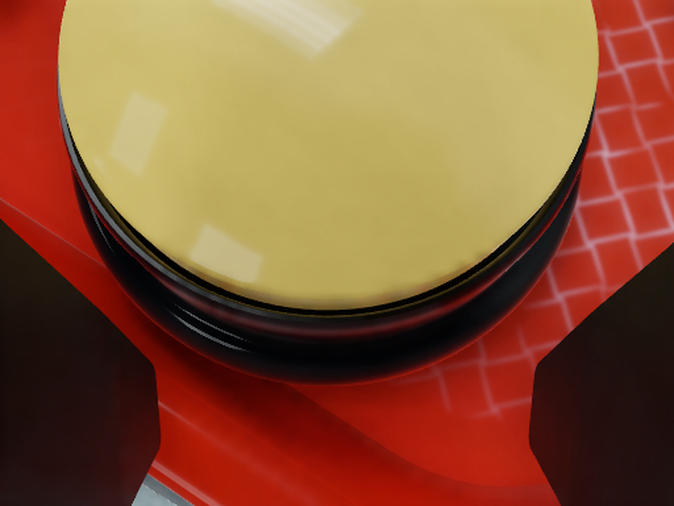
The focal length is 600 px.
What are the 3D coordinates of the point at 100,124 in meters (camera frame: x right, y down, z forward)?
(-0.029, -0.016, 0.073)

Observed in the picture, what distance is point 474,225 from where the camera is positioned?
0.07 metres

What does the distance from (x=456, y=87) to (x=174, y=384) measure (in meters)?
0.06

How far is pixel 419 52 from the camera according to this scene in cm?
7.1

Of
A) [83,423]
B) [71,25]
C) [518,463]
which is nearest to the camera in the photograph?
[83,423]

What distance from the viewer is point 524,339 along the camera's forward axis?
0.341 feet

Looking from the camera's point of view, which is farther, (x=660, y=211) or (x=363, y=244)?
(x=660, y=211)

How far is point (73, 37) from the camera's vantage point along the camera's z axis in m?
0.08

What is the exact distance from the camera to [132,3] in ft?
0.25

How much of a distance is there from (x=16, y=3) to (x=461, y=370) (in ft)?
0.37

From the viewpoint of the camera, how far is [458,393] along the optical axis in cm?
10.2

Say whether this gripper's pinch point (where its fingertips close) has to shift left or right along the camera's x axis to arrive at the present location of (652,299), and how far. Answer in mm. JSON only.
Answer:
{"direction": "right", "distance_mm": 25}

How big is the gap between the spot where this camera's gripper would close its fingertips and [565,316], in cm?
4.8

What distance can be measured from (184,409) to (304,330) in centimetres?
2.7

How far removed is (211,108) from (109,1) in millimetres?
21

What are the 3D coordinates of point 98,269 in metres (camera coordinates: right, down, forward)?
(-0.042, 0.003, 0.106)

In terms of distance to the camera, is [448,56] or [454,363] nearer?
[448,56]

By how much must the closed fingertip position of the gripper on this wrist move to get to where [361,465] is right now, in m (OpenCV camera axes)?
(0.003, 0.015, 0.018)

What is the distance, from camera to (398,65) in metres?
0.07

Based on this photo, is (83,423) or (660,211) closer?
(83,423)

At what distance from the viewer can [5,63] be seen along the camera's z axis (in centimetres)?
11.6

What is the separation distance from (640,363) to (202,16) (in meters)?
0.06

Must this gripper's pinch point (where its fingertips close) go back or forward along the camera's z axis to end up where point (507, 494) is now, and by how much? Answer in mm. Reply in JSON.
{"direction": "forward", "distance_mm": 20}

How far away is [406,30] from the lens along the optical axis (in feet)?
0.24

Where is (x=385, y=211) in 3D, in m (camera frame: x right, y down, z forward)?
(0.006, -0.005, 0.069)

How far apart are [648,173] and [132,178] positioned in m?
0.09

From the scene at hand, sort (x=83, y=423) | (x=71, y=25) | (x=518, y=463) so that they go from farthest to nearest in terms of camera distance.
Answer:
(x=518, y=463) → (x=71, y=25) → (x=83, y=423)
